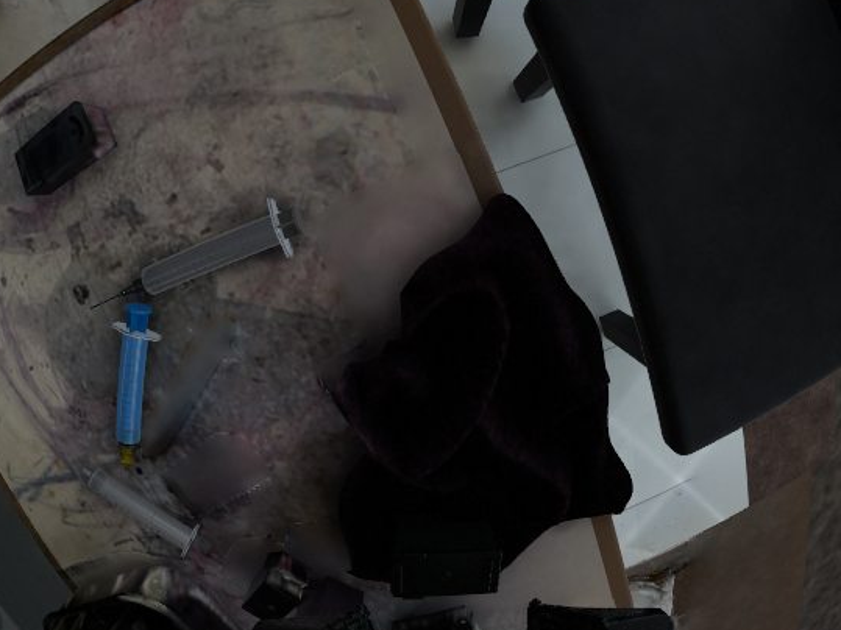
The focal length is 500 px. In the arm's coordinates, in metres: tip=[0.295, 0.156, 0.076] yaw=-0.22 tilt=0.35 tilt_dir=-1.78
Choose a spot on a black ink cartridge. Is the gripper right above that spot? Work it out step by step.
Black ink cartridge: at (431, 571)
Spot straight below the gripper: (438, 497)
Gap right in the picture ≈ -0.005 m
Gap up in the picture ≈ -0.021 m
Picture right, in the arm's axes = (cos(yaw), sin(yaw)) = (cos(-0.22), sin(-0.22)) = (0.976, -0.218)
Picture up, in the arm's axes = (-sin(yaw), cos(yaw)) = (0.218, 0.976)
Move = gap right · picture right + gap up · picture up = -0.005 · (0.976, -0.218) + (-0.021) · (0.218, 0.976) = (-0.009, -0.019) m
Goal = tip + move = (0.295, 0.156) + (-0.009, -0.019) = (0.286, 0.137) m
Length of the move = √((-0.009)² + (-0.019)²) = 0.021 m
Lined up (within 0.02 m)? 0.021 ≥ 0.02, so no
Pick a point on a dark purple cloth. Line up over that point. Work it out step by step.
Dark purple cloth: at (490, 423)
Spot straight below the gripper: (438, 497)
Gap right in the picture ≈ 0.023 m
Gap up in the picture ≈ 0.055 m
Picture right, in the arm's axes = (cos(yaw), sin(yaw)) = (cos(-0.22), sin(-0.22)) = (0.976, -0.218)
Picture up, in the arm's axes = (-sin(yaw), cos(yaw)) = (0.218, 0.976)
Move = gap right · picture right + gap up · picture up = 0.023 · (0.976, -0.218) + 0.055 · (0.218, 0.976) = (0.034, 0.049) m
Goal = tip + move = (0.295, 0.156) + (0.034, 0.049) = (0.329, 0.205) m
Length of the move = √(0.034² + 0.049²) = 0.060 m
Lined up before moving (within 0.02 m)? 0.060 ≥ 0.02, so no
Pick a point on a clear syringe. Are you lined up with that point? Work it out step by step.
Clear syringe: at (172, 270)
Spot straight below the gripper: (438, 497)
Gap right in the picture ≈ -0.132 m
Gap up in the picture ≈ 0.129 m
Picture right, in the arm's axes = (cos(yaw), sin(yaw)) = (cos(-0.22), sin(-0.22)) = (0.976, -0.218)
Picture up, in the arm's axes = (-sin(yaw), cos(yaw)) = (0.218, 0.976)
Move = gap right · picture right + gap up · picture up = -0.132 · (0.976, -0.218) + 0.129 · (0.218, 0.976) = (-0.101, 0.155) m
Goal = tip + move = (0.295, 0.156) + (-0.101, 0.155) = (0.194, 0.311) m
Length of the move = √((-0.101)² + 0.155²) = 0.185 m
Lined up (within 0.02 m)? 0.185 ≥ 0.02, so no
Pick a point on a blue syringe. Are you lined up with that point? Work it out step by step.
Blue syringe: at (125, 401)
Spot straight below the gripper: (438, 497)
Gap right in the picture ≈ -0.172 m
Gap up in the picture ≈ 0.059 m
Picture right, in the arm's axes = (cos(yaw), sin(yaw)) = (cos(-0.22), sin(-0.22)) = (0.976, -0.218)
Picture up, in the arm's axes = (-sin(yaw), cos(yaw)) = (0.218, 0.976)
Move = gap right · picture right + gap up · picture up = -0.172 · (0.976, -0.218) + 0.059 · (0.218, 0.976) = (-0.155, 0.095) m
Goal = tip + move = (0.295, 0.156) + (-0.155, 0.095) = (0.140, 0.251) m
Length of the move = √((-0.155)² + 0.095²) = 0.182 m
Lined up (within 0.02 m)? 0.182 ≥ 0.02, so no
